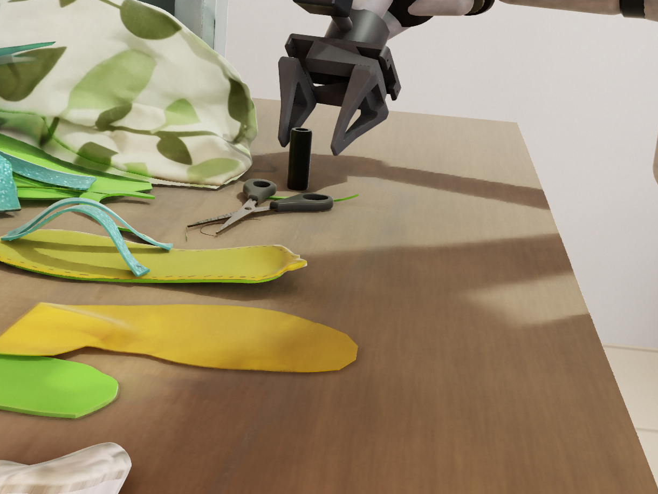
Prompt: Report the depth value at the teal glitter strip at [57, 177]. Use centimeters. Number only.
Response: 100.7

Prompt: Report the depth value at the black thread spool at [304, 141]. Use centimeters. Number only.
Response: 107.4

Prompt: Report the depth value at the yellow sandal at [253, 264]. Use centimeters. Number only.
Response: 81.9

